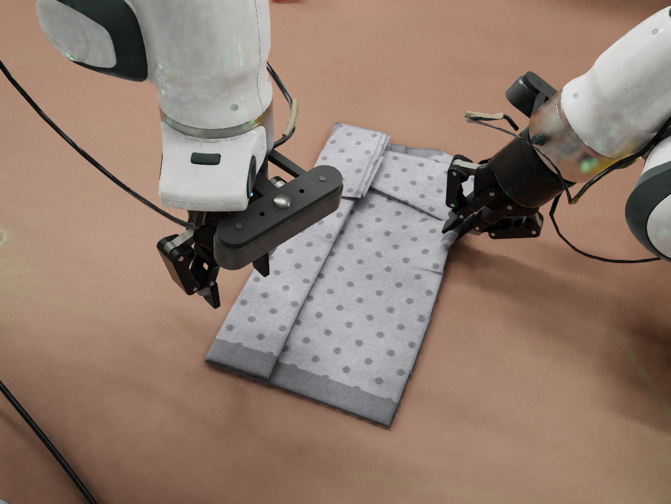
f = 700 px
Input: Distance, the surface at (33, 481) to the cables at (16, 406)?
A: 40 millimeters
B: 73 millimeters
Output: B
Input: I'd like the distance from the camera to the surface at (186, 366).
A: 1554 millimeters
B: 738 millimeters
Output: B
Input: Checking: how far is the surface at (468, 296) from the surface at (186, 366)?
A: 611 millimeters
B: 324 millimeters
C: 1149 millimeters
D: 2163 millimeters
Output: B
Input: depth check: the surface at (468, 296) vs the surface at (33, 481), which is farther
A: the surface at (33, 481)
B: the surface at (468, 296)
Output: B
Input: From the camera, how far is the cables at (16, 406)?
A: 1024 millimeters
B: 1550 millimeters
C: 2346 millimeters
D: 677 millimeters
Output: D
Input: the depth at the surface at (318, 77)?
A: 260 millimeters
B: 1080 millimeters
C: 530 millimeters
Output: B
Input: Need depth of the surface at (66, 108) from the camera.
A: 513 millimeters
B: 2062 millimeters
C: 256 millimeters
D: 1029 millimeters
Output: D
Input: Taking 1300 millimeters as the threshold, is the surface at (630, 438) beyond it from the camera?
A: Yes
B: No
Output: B
